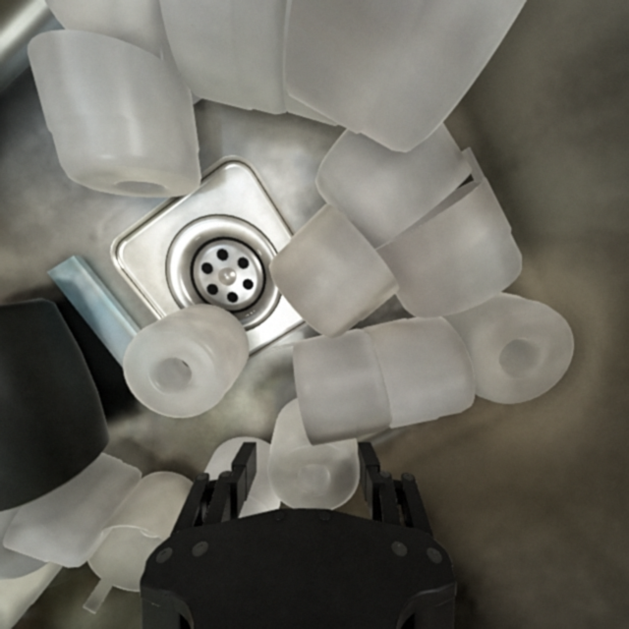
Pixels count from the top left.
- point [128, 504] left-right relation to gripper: Left.
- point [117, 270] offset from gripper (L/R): 11.1 cm left.
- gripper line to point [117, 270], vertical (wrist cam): 10.6 cm up.
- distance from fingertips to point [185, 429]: 9.1 cm.
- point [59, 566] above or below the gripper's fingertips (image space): Below.
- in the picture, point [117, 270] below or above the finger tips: Above.
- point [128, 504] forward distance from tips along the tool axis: 1.6 cm.
